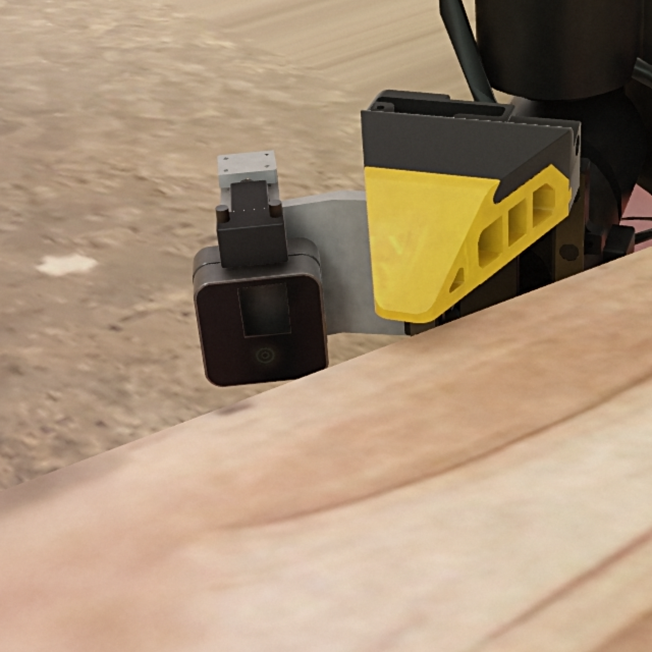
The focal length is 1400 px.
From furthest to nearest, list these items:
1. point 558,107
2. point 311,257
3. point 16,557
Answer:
point 558,107
point 311,257
point 16,557

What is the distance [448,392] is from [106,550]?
93 mm

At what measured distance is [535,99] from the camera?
18.89 inches

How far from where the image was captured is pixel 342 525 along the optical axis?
297 millimetres

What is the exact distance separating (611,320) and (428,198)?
2.30 inches

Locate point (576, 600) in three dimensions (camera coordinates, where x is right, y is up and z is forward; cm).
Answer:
(4.9, -5.4, 27.6)

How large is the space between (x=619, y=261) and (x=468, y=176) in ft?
0.201

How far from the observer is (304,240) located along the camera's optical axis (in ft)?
1.501

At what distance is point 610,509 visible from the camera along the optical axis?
11.78 inches

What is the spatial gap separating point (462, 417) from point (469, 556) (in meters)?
0.049

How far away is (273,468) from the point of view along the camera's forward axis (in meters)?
0.315

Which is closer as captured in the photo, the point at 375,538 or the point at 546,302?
the point at 375,538

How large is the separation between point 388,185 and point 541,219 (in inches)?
1.79

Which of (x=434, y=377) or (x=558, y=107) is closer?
(x=434, y=377)

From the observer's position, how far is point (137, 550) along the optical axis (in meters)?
0.293

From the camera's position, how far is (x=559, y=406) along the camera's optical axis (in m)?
0.331

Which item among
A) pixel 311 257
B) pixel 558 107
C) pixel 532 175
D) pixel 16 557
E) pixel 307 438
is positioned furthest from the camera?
pixel 558 107

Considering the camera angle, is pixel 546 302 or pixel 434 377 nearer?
pixel 434 377

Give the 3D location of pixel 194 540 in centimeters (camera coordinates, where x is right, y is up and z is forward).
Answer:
(-2.8, -4.5, 29.5)

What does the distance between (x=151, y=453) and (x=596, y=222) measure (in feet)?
0.633

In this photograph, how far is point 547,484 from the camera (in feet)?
1.007

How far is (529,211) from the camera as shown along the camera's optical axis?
1.196 ft

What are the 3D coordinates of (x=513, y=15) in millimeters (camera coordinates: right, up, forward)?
(61, 101, 457)
